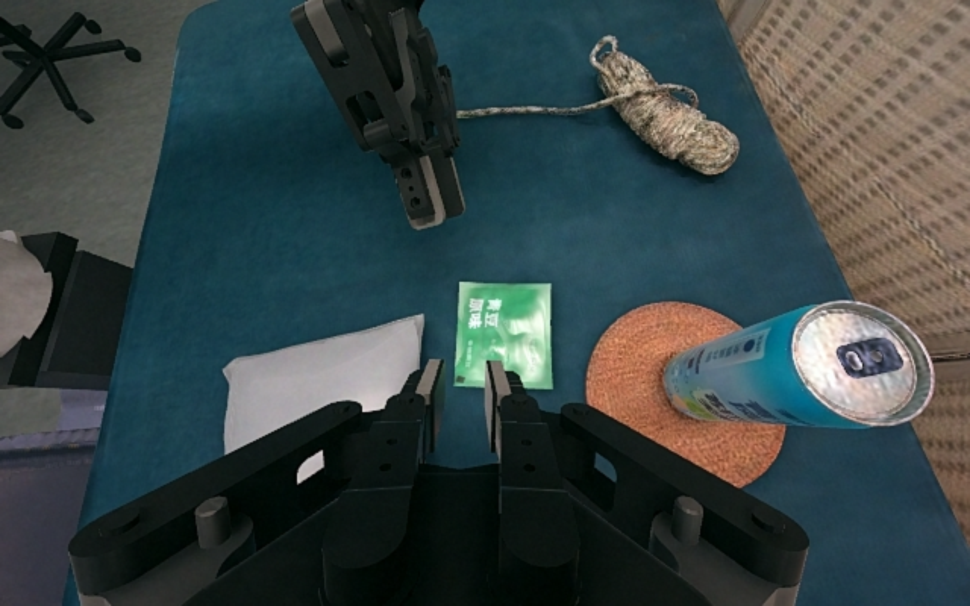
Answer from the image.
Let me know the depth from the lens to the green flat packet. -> 12.6 in
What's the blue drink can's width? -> 2.3 in
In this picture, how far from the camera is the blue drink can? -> 5.9 in
